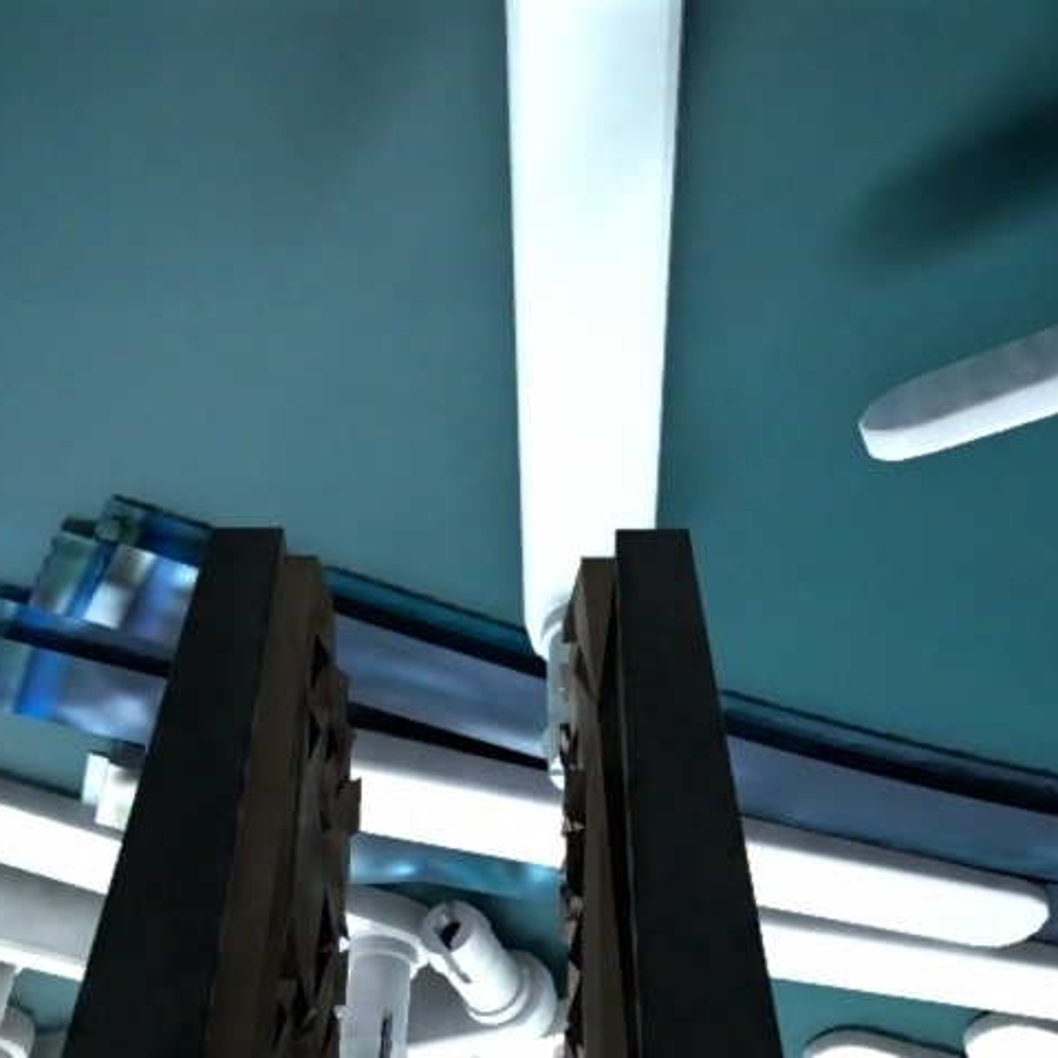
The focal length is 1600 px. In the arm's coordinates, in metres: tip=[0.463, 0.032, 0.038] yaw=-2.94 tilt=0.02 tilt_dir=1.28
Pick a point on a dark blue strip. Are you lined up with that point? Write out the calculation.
Dark blue strip: at (834, 792)
Spot straight below the gripper: (485, 178)
Offset right in the picture ≈ 0.040 m
Offset up in the picture ≈ -0.084 m
Picture right, in the arm's axes = (cos(yaw), sin(yaw)) = (cos(-2.94), sin(-2.94)) = (-0.980, -0.200)
Picture up, in the arm's axes = (-sin(yaw), cos(yaw)) = (0.200, -0.980)
Move = offset right · picture right + offset up · picture up = 0.040 · (-0.980, -0.200) + (-0.084) · (0.200, -0.980) = (-0.056, 0.074) m
Target = tip + move = (0.463, 0.032) + (-0.056, 0.074) = (0.407, 0.106) m
Length of the move = √((-0.056)² + 0.074²) = 0.093 m
Lined up (within 0.02 m)? 0.093 ≥ 0.02, so no
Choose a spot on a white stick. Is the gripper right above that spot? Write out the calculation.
White stick: at (902, 902)
Spot straight below the gripper: (485, 178)
Offset right in the picture ≈ 0.051 m
Offset up in the picture ≈ -0.102 m
Picture right, in the arm's axes = (cos(yaw), sin(yaw)) = (cos(-2.94), sin(-2.94)) = (-0.980, -0.200)
Picture up, in the arm's axes = (-sin(yaw), cos(yaw)) = (0.200, -0.980)
Move = offset right · picture right + offset up · picture up = 0.051 · (-0.980, -0.200) + (-0.102) · (0.200, -0.980) = (-0.070, 0.090) m
Target = tip + move = (0.463, 0.032) + (-0.070, 0.090) = (0.393, 0.122) m
Length of the move = √((-0.070)² + 0.090²) = 0.114 m
Lined up (within 0.02 m)? 0.114 ≥ 0.02, so no
